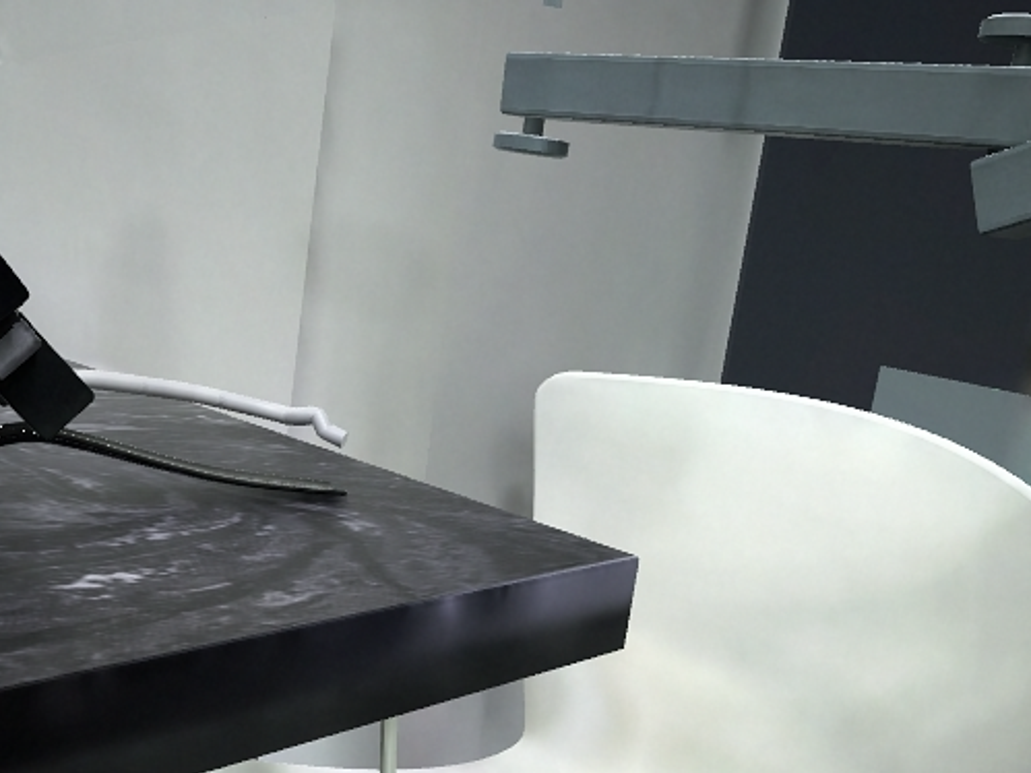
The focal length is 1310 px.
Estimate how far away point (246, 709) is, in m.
0.36
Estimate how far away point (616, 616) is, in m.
0.49
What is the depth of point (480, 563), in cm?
45.0
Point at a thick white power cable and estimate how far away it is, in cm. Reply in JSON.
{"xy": [94, 379], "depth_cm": 56.9}
